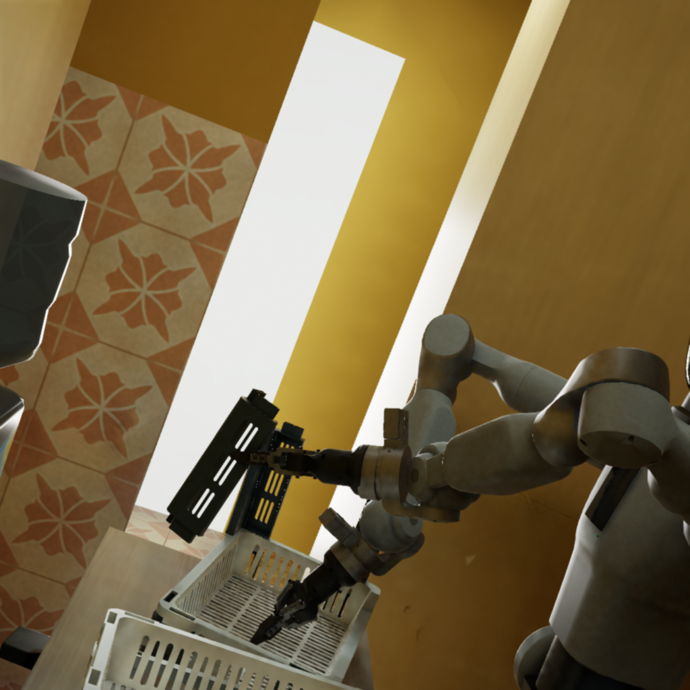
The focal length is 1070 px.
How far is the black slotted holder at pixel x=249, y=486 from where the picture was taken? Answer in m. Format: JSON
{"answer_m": 1.88}
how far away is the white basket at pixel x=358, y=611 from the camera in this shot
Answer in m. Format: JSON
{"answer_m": 1.89}
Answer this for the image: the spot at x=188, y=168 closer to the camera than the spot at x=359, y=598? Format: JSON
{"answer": false}
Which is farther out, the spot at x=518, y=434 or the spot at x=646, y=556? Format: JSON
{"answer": "spot at x=646, y=556"}
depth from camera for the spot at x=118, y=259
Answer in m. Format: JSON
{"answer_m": 2.52}
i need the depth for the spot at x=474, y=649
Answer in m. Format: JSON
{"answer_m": 2.50}
